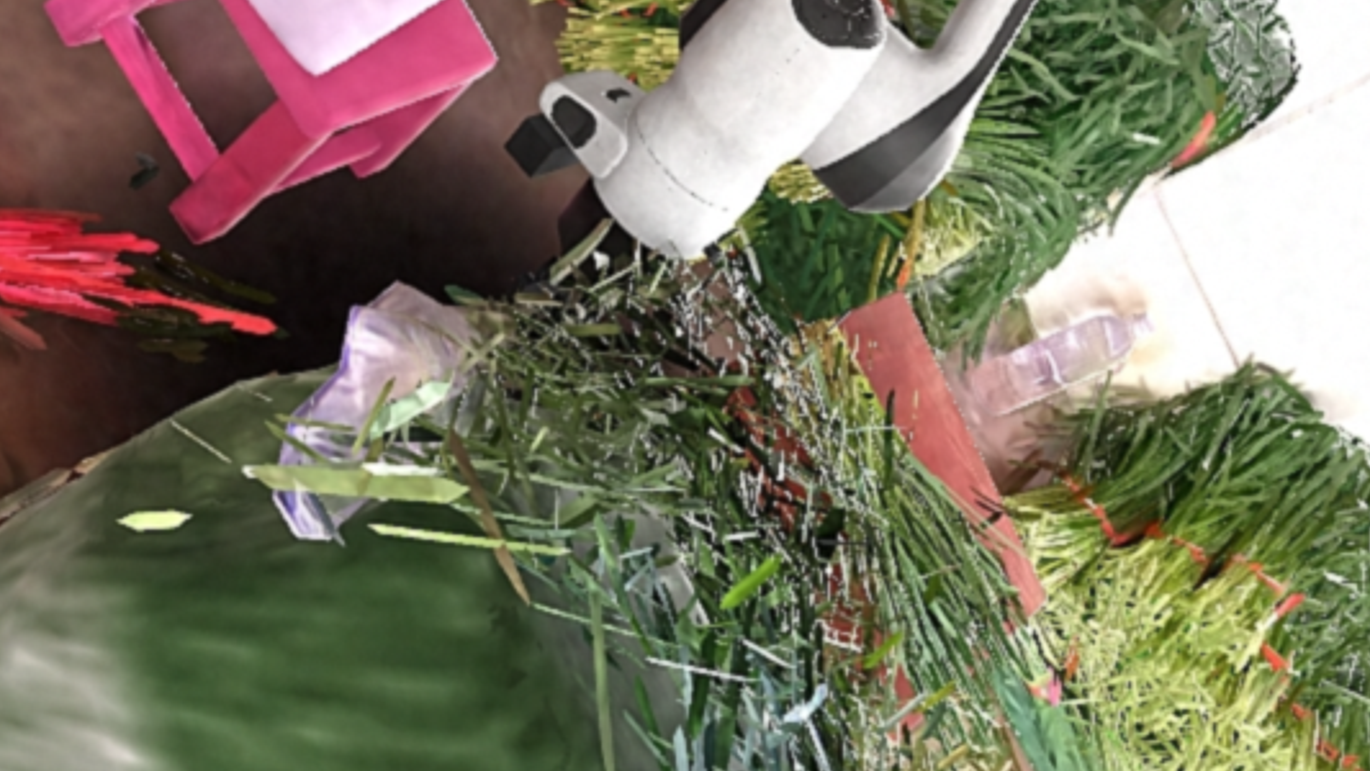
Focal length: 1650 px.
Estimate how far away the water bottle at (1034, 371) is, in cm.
217.1
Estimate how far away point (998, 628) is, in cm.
150.5
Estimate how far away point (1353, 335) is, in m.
2.022
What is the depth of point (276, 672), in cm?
69.5
